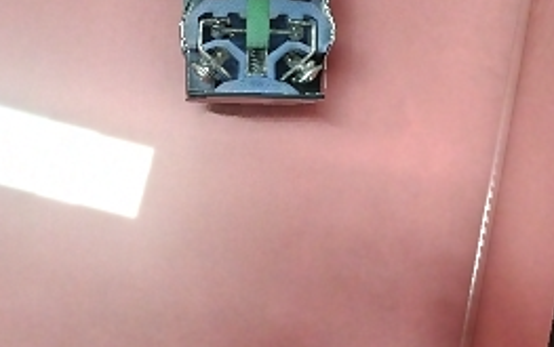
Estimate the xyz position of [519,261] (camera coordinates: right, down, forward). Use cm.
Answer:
(5.8, 2.1, 22.7)

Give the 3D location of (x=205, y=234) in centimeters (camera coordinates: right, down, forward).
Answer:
(-1.9, 1.6, 24.0)

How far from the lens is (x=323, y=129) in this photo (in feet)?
0.803

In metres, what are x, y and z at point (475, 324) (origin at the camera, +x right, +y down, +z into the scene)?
(0.051, 0.040, 0.245)

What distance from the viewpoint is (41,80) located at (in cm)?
23.7

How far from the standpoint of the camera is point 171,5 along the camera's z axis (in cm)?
24.1

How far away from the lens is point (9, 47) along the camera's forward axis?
0.237 meters

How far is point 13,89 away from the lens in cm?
23.6

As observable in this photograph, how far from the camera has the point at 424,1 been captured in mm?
249

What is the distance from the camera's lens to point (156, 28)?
0.790 feet

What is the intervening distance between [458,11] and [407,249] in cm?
6.5

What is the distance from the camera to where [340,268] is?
0.800 ft

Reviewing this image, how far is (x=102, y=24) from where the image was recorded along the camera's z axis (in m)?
0.239
